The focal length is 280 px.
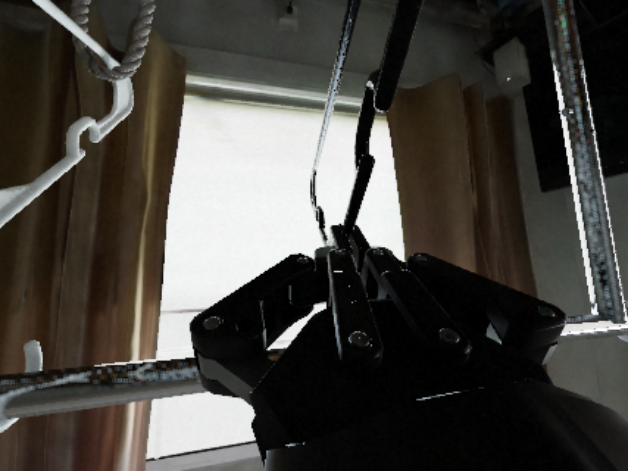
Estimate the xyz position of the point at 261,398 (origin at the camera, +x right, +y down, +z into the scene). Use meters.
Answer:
(-0.013, 0.040, 0.068)

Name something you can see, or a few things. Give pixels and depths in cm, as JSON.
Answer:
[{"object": "clothes rack", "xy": [586, 150], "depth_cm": 26.7}, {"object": "grey rope", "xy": [140, 19], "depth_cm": 25.2}, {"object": "black hanger", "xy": [396, 41], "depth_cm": 8.0}]

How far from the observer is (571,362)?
1398mm

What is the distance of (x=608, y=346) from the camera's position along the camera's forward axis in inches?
54.14

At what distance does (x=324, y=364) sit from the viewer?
7.5 centimetres

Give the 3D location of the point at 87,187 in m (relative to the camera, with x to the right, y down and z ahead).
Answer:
(-0.631, -0.133, 0.782)

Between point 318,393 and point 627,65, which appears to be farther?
point 627,65

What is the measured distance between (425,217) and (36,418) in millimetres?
1401

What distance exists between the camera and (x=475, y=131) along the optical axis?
123.6 centimetres

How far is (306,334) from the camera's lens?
0.283 ft

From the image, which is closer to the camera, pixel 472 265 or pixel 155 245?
pixel 155 245

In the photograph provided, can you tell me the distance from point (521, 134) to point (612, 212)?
1.961ft

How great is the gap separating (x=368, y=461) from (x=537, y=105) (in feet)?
5.346

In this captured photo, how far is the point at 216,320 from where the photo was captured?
0.085 m

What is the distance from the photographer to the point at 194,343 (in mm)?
86

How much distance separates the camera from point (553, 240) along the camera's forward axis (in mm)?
1501

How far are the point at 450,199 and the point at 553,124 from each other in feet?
1.756

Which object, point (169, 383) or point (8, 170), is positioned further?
point (8, 170)
